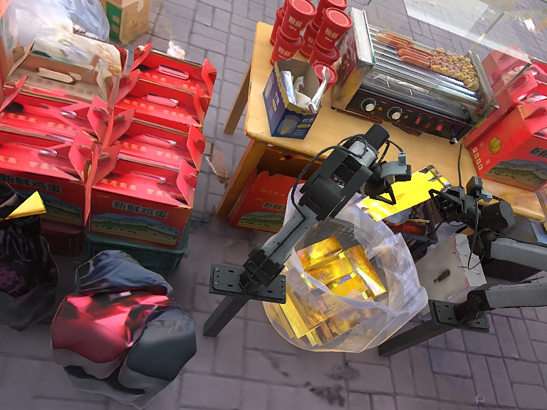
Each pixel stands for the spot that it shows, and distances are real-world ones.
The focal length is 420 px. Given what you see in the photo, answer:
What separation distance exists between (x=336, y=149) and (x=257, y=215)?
2.780 feet

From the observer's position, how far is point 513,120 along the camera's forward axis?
1.473 m

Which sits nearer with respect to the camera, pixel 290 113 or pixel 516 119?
pixel 290 113

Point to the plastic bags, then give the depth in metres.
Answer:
(108, 340), 0.922 metres

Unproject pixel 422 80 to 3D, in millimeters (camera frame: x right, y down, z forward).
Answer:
(507, -427, 1440)

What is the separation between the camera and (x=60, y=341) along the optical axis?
2.928ft

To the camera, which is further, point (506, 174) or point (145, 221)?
point (506, 174)

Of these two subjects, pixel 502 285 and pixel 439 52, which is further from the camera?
pixel 439 52

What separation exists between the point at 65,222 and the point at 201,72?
0.652m

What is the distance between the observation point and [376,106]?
1.459 metres

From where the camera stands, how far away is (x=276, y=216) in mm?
1673

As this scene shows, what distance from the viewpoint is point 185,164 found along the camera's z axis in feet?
3.988

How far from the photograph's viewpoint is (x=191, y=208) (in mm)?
1202

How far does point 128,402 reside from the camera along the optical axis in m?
1.181

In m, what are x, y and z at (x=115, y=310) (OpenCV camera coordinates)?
(-0.361, 0.241, 0.960)

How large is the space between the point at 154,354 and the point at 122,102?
78.7 centimetres

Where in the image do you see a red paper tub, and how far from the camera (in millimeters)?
[331, 24], 1335 millimeters

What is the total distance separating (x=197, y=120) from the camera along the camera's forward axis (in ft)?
4.548

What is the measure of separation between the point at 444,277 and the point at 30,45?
5.383 ft
